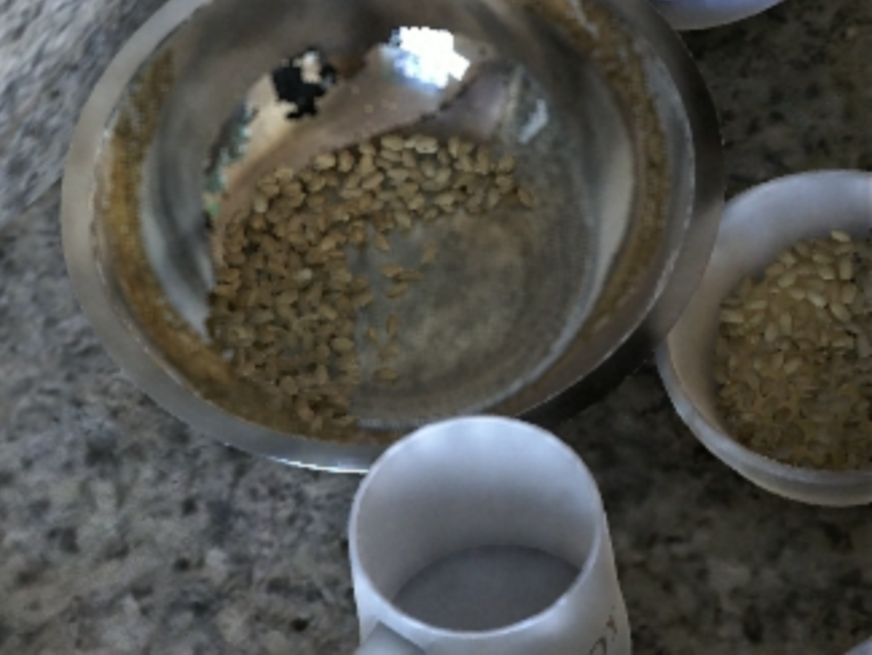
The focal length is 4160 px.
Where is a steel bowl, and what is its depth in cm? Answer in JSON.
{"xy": [173, 135], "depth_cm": 159.5}
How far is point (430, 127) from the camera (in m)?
1.621
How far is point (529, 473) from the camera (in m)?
1.457
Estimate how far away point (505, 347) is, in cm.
156.8
